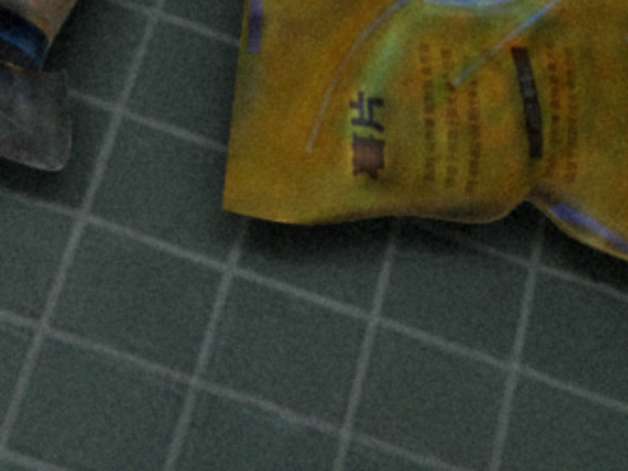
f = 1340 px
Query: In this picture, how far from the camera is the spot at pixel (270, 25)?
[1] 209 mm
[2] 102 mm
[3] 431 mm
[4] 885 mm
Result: [3] 431 mm
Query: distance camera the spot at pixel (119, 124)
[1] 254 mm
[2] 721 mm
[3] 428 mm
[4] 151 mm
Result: [3] 428 mm
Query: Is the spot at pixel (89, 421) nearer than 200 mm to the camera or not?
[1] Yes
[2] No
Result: [2] No
